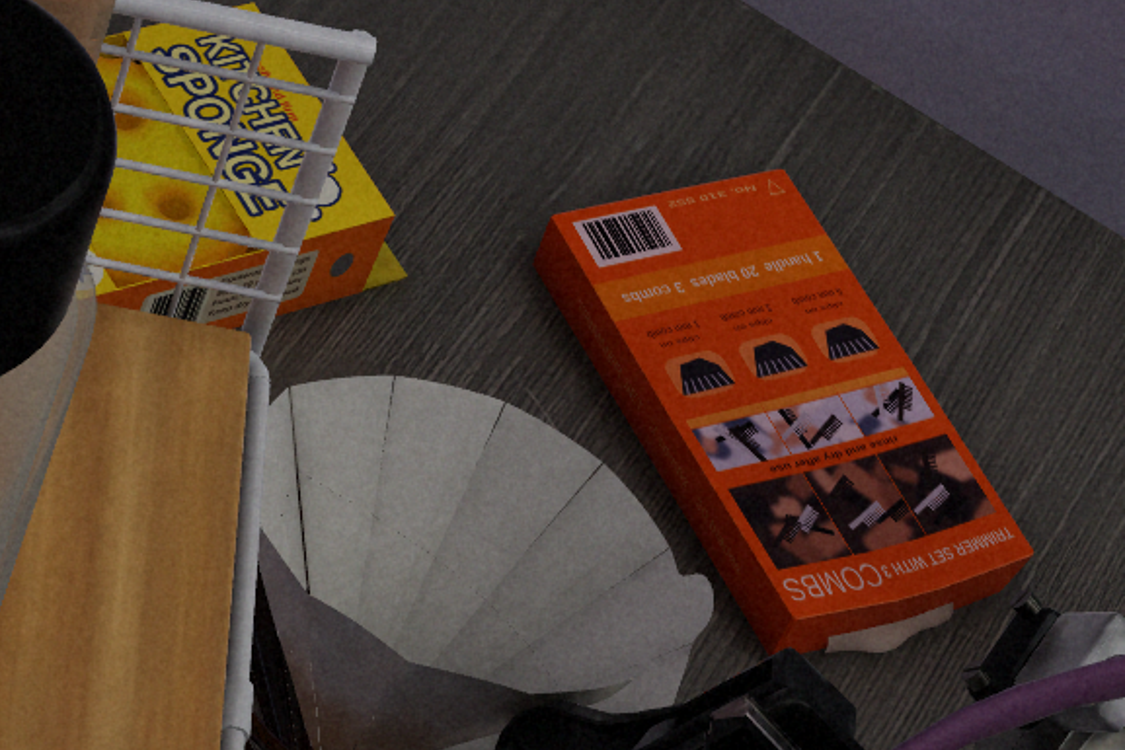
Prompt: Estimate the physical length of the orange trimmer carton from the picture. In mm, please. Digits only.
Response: 182

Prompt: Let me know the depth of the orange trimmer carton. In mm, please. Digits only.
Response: 1128

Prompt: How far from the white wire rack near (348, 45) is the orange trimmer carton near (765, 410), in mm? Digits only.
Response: 630

